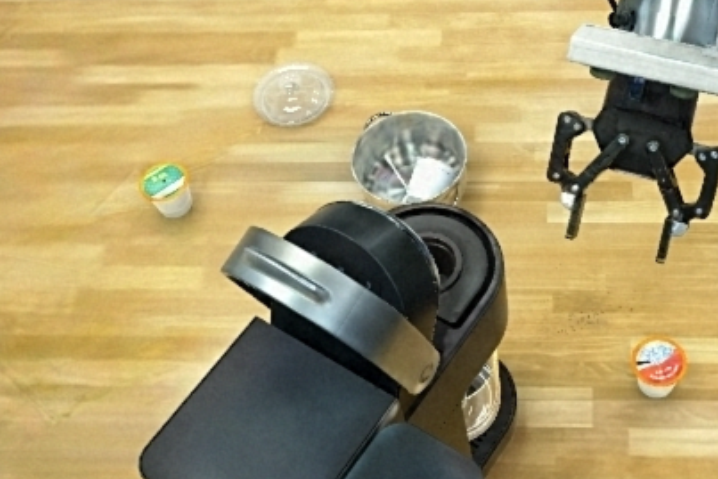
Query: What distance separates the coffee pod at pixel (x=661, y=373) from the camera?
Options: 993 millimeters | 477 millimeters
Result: 993 millimeters
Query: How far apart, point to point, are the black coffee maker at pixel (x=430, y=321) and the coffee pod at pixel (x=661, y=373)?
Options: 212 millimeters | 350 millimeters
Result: 350 millimeters
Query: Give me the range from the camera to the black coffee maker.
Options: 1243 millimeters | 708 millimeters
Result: 708 millimeters
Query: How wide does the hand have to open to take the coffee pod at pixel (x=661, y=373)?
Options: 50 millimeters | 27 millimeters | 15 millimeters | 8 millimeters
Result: 50 millimeters
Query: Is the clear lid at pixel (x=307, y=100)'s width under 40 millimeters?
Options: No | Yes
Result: No
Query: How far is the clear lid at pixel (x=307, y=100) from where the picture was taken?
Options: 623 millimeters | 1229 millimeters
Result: 1229 millimeters
